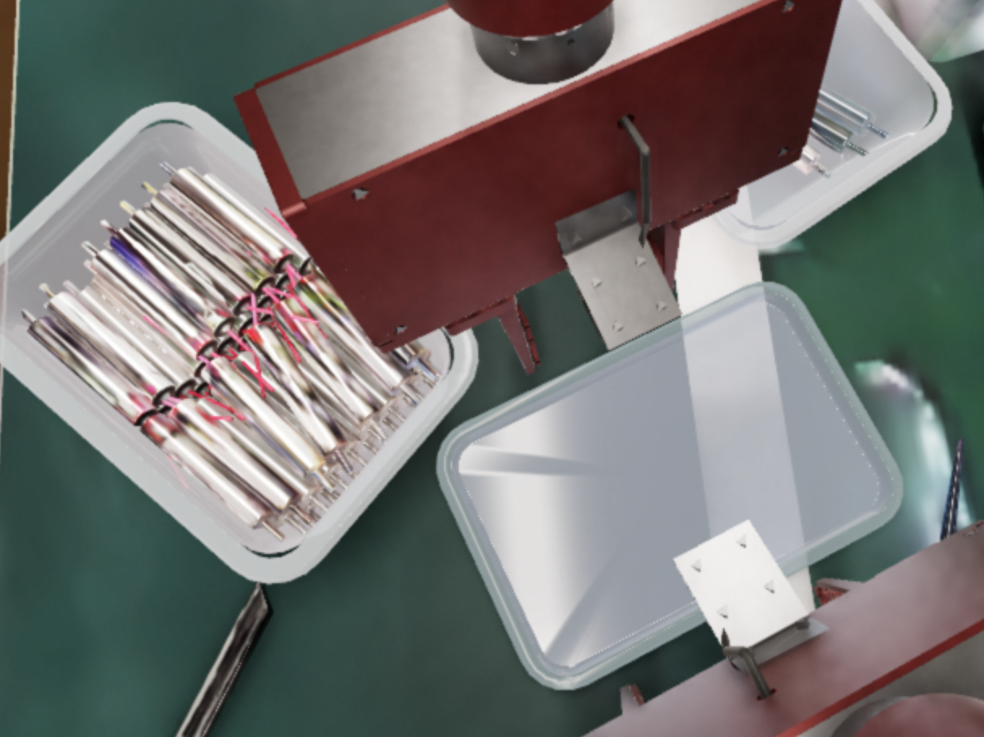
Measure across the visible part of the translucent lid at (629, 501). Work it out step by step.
Physical span ~ 17.9 cm
Edge pixels: (481, 575), (854, 389)
Span in the image = sqrt((854 - 481)**2 + (575 - 389)**2) = 417 px
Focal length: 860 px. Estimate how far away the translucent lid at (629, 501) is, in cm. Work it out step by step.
Depth = focal length * physical span / span in the image = 860 * 17.9 / 417 = 36.9 cm
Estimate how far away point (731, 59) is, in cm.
23.8
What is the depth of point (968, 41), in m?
0.41
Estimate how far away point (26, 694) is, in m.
0.35
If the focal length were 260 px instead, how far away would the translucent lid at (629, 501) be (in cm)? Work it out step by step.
Depth = focal length * physical span / span in the image = 260 * 17.9 / 417 = 11.2 cm
